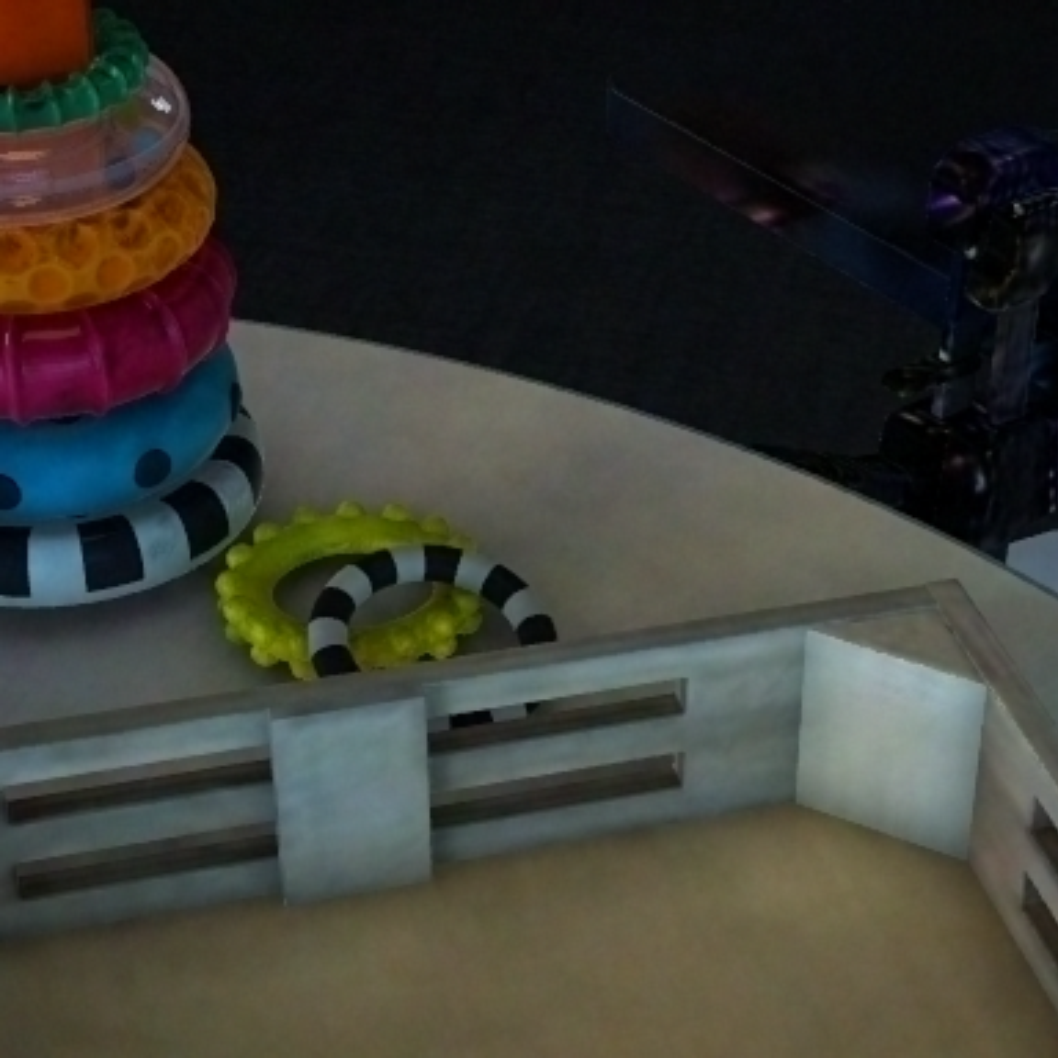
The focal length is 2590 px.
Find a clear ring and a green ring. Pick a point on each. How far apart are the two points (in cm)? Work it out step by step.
Clear ring: pixel (75, 152), depth ≈ 59.3 cm
Green ring: pixel (23, 114), depth ≈ 59.3 cm
Offset in the image plane ≈ 1.5 cm
Depth offset = 59.3 - 59.3 = 0.0 cm
Straight-line distance = √(offset in the image plane² + depth offset²) = √(1.5² + 0.0²) = 1.5 cm
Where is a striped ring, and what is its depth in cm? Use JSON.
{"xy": [444, 568], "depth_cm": 63.8}
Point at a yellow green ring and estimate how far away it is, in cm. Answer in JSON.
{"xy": [290, 637], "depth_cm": 62.7}
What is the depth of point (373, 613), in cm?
65.6
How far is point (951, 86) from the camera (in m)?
0.99
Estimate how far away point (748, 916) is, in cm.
55.8
